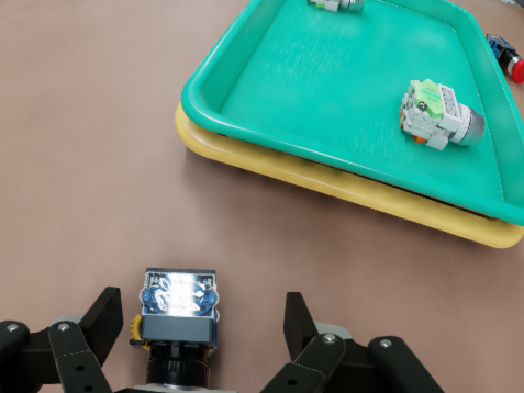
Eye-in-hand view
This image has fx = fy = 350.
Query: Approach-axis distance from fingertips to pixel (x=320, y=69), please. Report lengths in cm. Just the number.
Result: 12.3
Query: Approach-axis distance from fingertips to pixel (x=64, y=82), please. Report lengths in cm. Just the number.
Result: 16.1
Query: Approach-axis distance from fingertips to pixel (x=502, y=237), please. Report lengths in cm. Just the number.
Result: 1.3
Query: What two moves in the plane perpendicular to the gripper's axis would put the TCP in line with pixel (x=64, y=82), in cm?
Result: 14.7 left, 13.2 up
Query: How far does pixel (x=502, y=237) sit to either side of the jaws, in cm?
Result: 18.4 right
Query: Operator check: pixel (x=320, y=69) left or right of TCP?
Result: right
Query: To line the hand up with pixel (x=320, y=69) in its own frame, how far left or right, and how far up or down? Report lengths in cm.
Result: 8.5 right, 13.1 up
